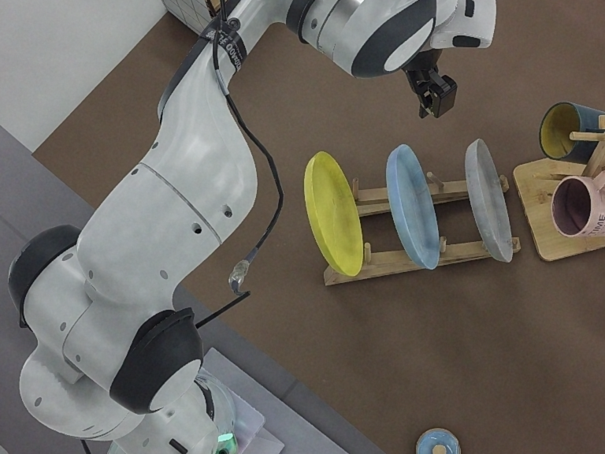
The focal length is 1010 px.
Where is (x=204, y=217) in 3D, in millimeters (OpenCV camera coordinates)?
(-90, -9, 920)

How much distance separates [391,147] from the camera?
161.4 cm

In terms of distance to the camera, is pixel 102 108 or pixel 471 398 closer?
pixel 471 398

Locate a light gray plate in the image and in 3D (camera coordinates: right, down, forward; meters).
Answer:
(483,170), at (0.274, -0.085, 1.529)

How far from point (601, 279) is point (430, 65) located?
0.543 metres

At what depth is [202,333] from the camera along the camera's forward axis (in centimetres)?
233.3

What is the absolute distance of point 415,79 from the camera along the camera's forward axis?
3.943 ft

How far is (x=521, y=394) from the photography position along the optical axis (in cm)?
149.3

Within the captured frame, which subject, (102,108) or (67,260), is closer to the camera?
(67,260)

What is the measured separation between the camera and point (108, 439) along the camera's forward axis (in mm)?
1165

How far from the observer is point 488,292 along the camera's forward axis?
1538mm

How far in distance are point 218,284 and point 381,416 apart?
0.326 metres

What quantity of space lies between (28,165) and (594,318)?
59.41 inches

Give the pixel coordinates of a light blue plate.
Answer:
(416, 243)

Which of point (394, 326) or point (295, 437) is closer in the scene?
point (394, 326)

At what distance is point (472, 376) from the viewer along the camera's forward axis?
59.34 inches

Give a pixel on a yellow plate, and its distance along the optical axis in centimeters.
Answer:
(330,218), 143.5 centimeters

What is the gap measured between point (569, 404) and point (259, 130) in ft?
2.115

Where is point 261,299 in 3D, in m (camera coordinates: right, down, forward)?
(-0.064, 0.114, 1.570)

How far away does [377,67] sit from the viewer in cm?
99.1
